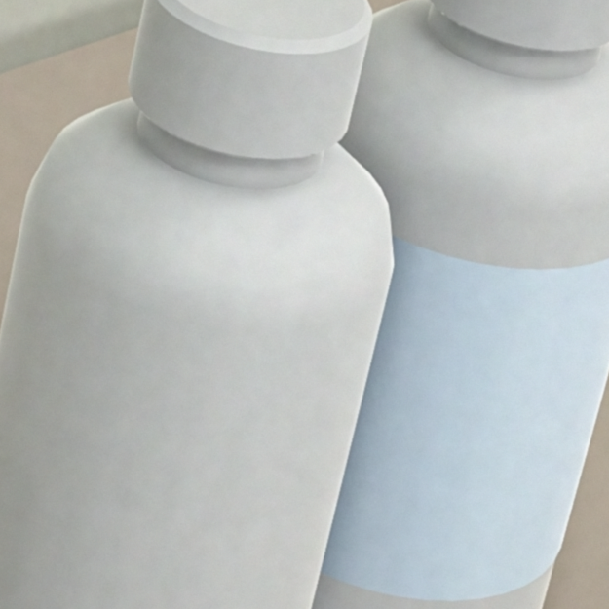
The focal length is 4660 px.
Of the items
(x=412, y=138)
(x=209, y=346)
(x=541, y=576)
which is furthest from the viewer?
(x=541, y=576)

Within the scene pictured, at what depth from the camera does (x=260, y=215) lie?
55.1cm

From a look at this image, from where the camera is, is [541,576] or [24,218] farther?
[541,576]

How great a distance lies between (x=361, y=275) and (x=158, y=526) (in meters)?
0.039

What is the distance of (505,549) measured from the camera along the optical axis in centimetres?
61.8

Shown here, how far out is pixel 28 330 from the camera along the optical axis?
56.2 centimetres

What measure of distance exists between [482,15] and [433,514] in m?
0.069

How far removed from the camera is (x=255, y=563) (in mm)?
570

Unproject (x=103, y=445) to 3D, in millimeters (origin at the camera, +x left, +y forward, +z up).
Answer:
(24, 559, -17)

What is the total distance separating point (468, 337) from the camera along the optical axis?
59.7 cm

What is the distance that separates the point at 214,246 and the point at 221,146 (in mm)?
12

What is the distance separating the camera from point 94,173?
555mm

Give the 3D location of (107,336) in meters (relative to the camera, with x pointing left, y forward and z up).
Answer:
(0.023, 0.553, -0.004)

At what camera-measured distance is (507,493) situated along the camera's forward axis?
61.2 cm

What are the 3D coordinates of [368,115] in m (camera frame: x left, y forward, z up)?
(-0.008, 0.592, 0.024)

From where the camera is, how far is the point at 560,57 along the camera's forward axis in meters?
0.591

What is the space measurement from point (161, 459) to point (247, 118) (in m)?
0.044

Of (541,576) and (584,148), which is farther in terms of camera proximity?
(541,576)

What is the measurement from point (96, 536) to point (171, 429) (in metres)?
0.019

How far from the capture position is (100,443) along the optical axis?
1.835 ft

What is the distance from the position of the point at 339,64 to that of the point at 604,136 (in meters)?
0.057

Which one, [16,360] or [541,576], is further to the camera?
[541,576]

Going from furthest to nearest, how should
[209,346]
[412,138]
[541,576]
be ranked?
1. [541,576]
2. [412,138]
3. [209,346]
